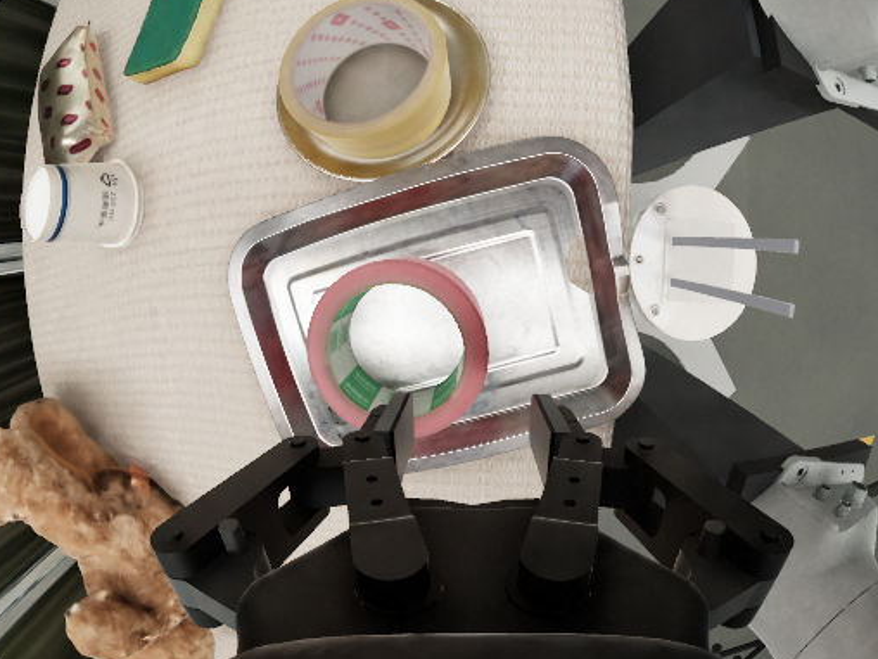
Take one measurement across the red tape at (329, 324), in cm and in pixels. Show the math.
Physical size ≈ 10.0 cm
Opposite edges: (308, 330), (488, 358)
Apparent size = √((488 − 308)² + (358 − 330)²) = 182 px
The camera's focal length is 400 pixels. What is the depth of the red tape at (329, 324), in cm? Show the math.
Distance = focal length × physical size / apparent size = 400 × 10.0 / 182 = 22.0 cm
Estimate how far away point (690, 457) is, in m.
0.346
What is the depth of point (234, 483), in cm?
8.0
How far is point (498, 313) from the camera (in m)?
0.252
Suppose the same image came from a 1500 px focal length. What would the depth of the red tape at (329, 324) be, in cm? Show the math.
Distance = focal length × physical size / apparent size = 1500 × 10.0 / 182 = 82.4 cm
